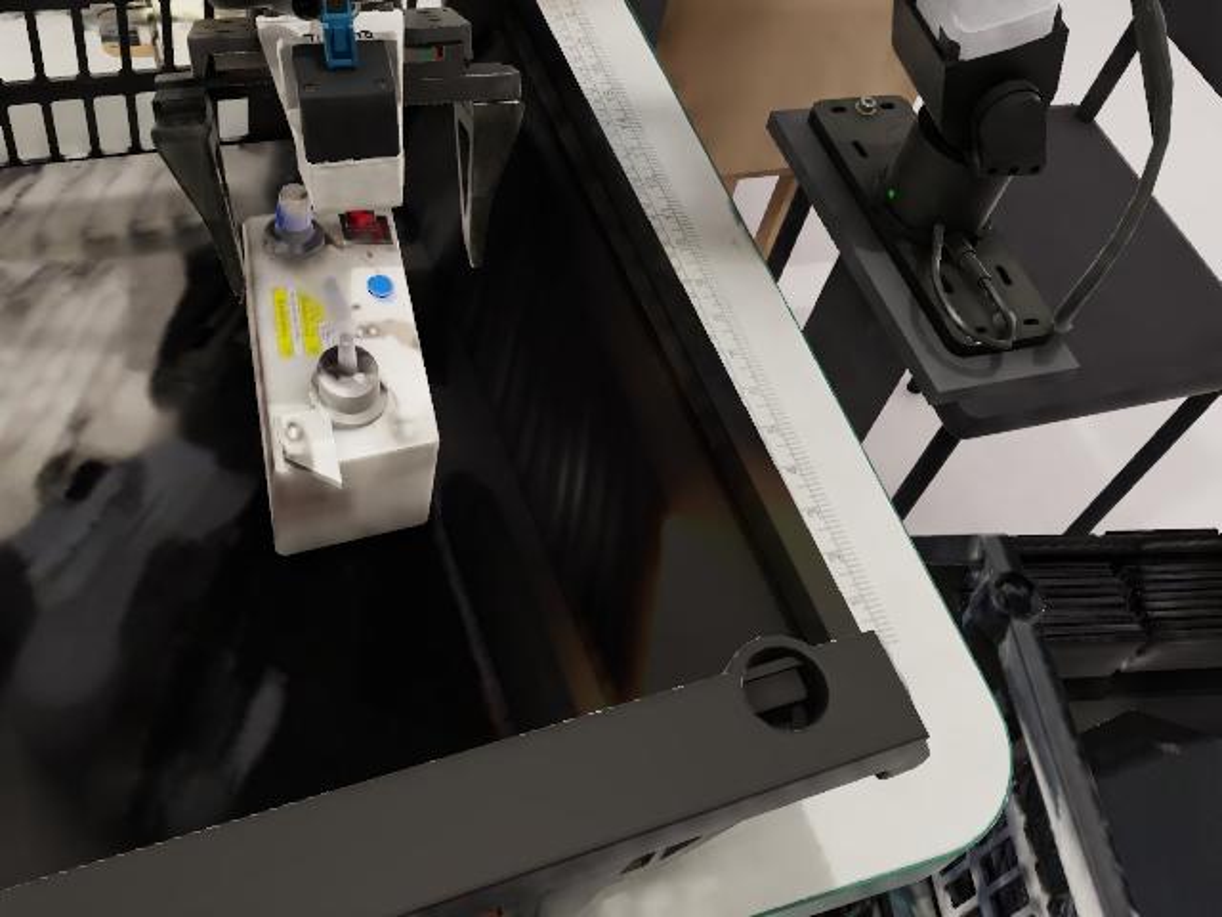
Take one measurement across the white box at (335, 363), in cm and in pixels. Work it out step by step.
Physical span ≈ 7.0 cm
Edge pixels: (254, 373), (421, 353)
Span in pixels = √((421 − 254)² + (373 − 353)²) = 168 px
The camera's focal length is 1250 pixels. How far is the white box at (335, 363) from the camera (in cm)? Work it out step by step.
Depth = focal length × physical span ÷ span in pixels = 1250 × 7.0 ÷ 168 = 52.1 cm
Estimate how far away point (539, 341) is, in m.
0.578
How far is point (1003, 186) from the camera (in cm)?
67.9
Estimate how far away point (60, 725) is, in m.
0.454
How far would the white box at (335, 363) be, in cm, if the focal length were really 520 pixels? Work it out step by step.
Depth = focal length × physical span ÷ span in pixels = 520 × 7.0 ÷ 168 = 21.7 cm
